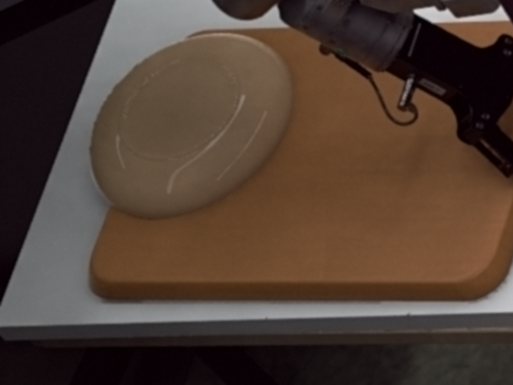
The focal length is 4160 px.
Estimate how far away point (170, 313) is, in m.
3.231
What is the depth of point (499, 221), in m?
3.134
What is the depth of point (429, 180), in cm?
318.8
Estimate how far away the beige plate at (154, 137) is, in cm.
330.2
